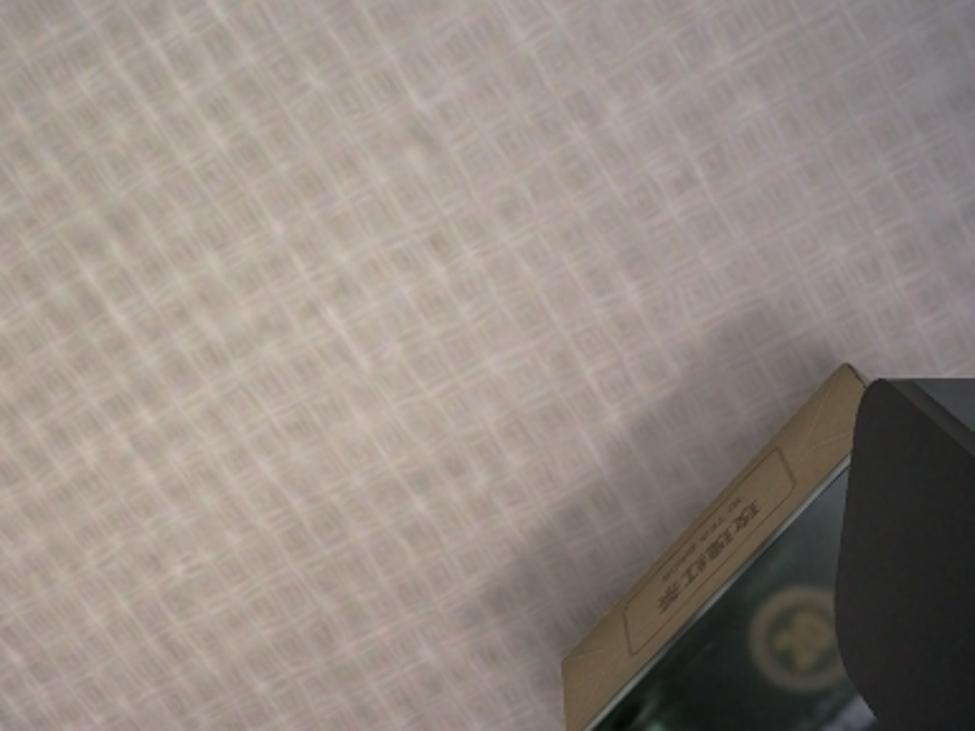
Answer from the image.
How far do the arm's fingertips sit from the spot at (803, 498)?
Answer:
Approx. 19.0 centimetres
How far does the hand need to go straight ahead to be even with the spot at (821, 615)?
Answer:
Approx. 14.8 centimetres
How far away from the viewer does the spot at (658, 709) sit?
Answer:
Approx. 28.5 centimetres
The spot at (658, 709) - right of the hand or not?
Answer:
Yes
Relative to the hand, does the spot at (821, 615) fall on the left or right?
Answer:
Right
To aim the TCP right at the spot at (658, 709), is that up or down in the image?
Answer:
Down
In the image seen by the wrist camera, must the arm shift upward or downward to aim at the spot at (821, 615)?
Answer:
Down
